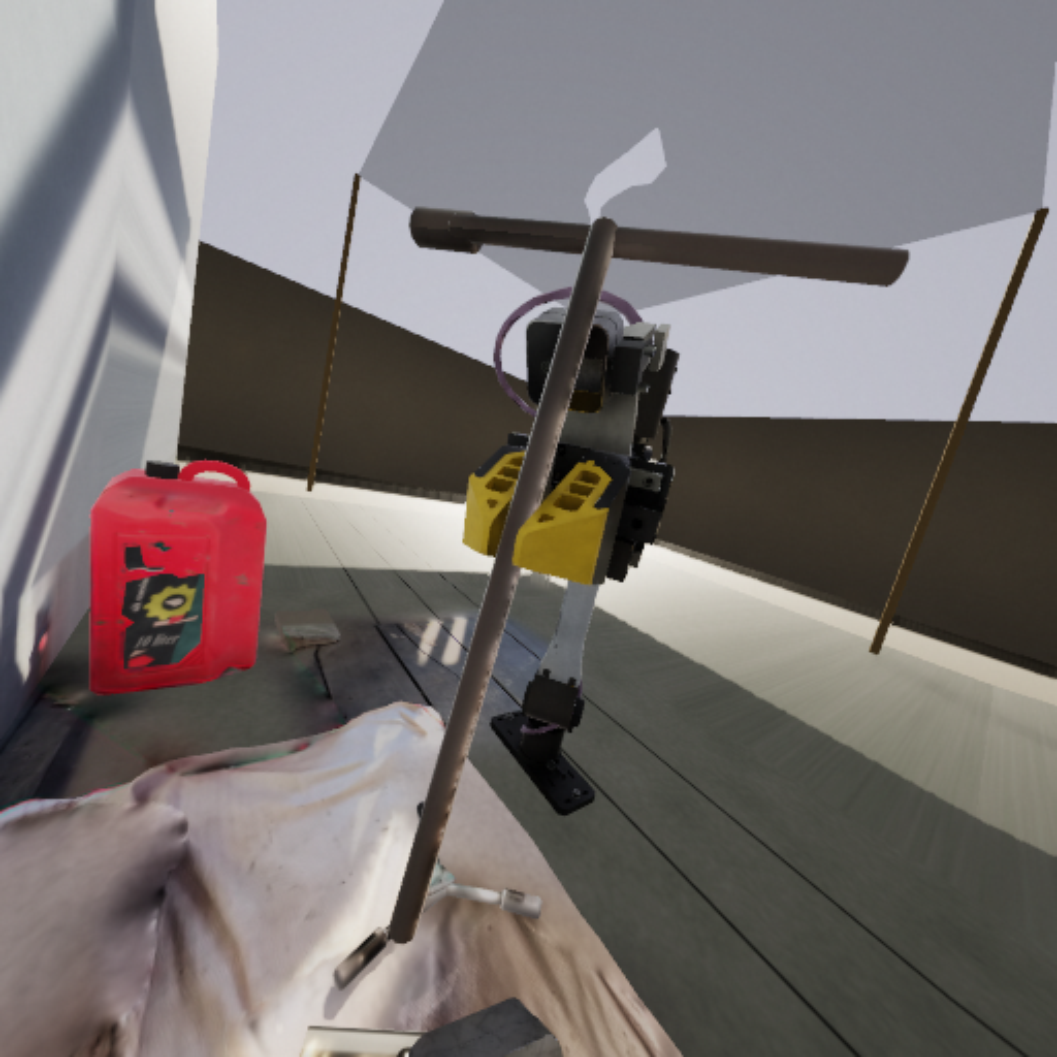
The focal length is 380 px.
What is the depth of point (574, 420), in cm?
22.0
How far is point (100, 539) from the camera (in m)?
0.50
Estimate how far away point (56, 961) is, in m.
0.28
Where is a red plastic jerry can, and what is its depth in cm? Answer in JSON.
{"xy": [145, 628], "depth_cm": 54.4}
